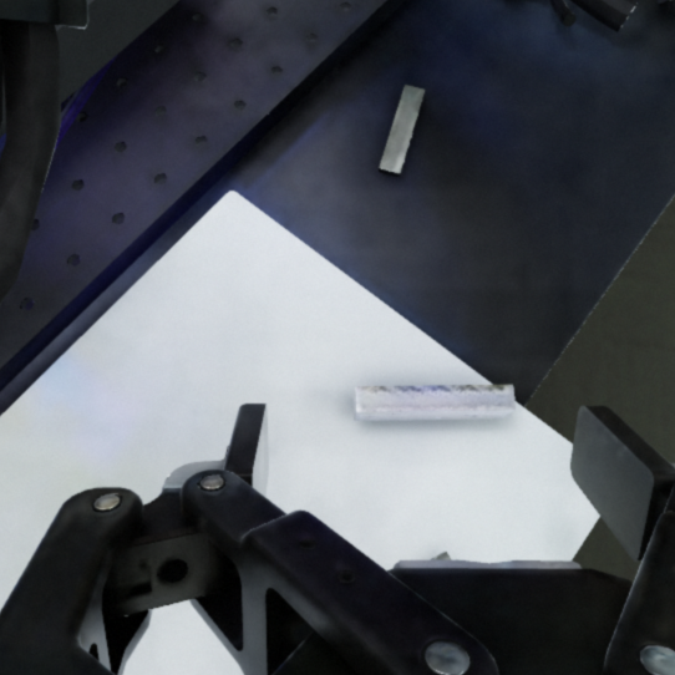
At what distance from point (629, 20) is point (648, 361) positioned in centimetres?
85.9

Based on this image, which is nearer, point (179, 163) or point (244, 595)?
point (244, 595)

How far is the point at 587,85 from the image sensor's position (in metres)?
0.291

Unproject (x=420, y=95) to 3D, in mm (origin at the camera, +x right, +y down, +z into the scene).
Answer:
(39, -116, 282)

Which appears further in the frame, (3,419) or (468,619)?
(3,419)

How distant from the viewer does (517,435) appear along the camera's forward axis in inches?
9.07

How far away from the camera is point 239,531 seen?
97mm

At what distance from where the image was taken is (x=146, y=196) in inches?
9.93

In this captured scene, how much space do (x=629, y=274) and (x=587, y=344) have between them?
0.164 metres

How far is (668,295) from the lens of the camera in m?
1.079

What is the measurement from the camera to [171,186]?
0.254m

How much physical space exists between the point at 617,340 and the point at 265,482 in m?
1.036

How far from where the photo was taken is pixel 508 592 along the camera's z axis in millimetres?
89

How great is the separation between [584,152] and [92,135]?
226 millimetres

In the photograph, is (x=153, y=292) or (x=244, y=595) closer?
(x=244, y=595)

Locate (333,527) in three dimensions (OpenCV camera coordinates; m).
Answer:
(-0.002, 0.070, 0.218)

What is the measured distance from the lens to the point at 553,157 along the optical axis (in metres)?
0.277
